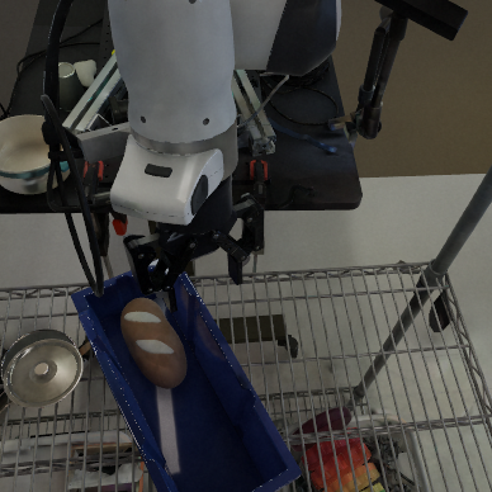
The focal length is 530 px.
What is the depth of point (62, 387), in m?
0.682
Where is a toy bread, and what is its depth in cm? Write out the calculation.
Location: (165, 362)
Opposite edges: (129, 303), (178, 385)
Apparent span = sqrt((178 - 129)^2 + (385 - 303)^2) = 96 px
Actual span: about 13.4 cm
Distance from the camera = focal length * actual span / apparent span = 530 * 13.4 / 96 = 74.0 cm
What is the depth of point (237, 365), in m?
0.614
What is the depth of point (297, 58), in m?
0.445
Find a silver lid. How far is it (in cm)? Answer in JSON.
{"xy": [27, 377], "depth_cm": 68.5}
